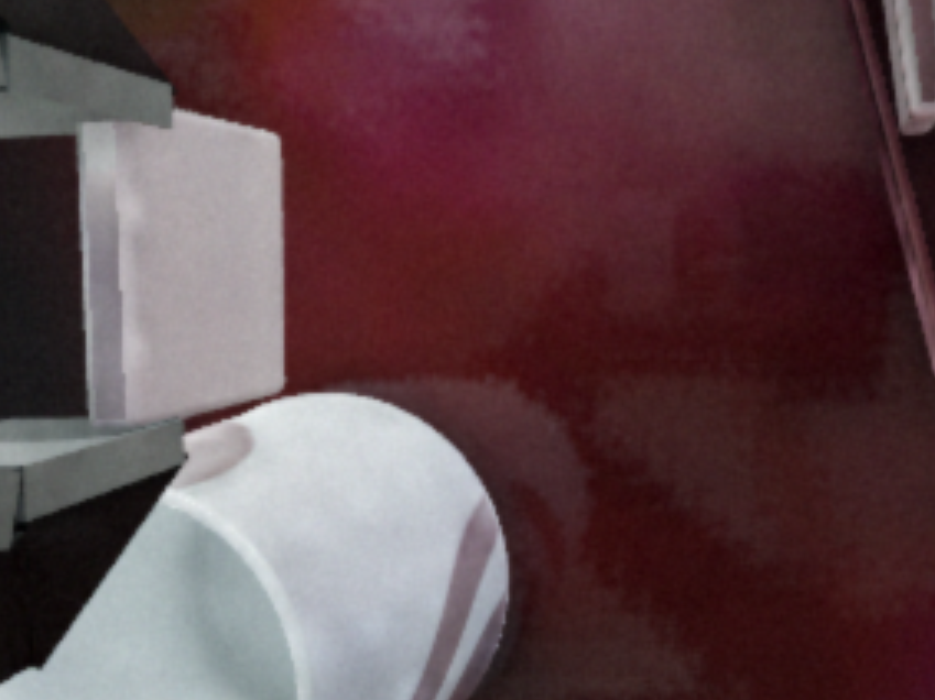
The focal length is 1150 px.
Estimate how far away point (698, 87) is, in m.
0.285
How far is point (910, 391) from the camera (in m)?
0.272
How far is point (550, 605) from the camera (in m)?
0.300
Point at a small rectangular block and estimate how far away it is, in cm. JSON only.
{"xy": [176, 328], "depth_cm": 15.9}
